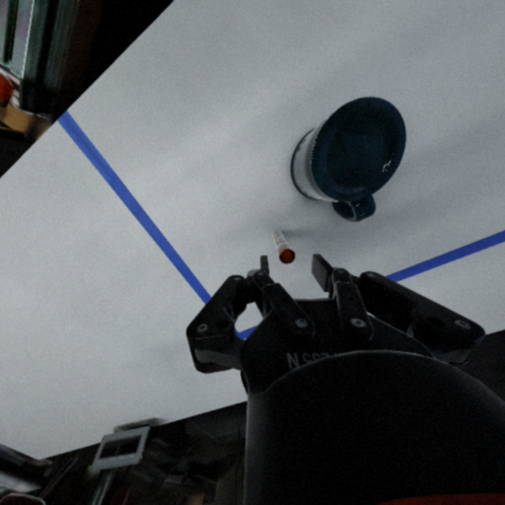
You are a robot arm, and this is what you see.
The mug less wide than 46 mm? Reply YES or NO.
NO

Could you estimate how far the mug is from the camera in mm?
168 mm

